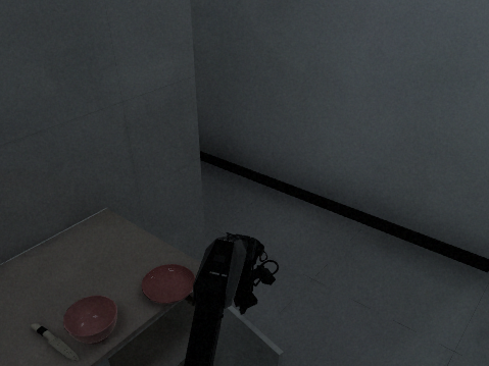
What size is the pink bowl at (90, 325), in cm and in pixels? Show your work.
True size ≈ 15.1 cm
Edges: (73, 337), (111, 299)
Size in the image = √((111 - 73)² + (337 - 299)²) = 54 px
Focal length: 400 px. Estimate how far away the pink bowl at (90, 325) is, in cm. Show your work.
Distance from the camera = focal length · true size / size in the image = 400 · 15.1 / 54 = 111.9 cm
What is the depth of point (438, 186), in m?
2.342
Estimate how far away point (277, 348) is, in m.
1.111
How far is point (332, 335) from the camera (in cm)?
206.6
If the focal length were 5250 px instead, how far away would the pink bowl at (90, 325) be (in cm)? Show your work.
Distance from the camera = focal length · true size / size in the image = 5250 · 15.1 / 54 = 1468.1 cm
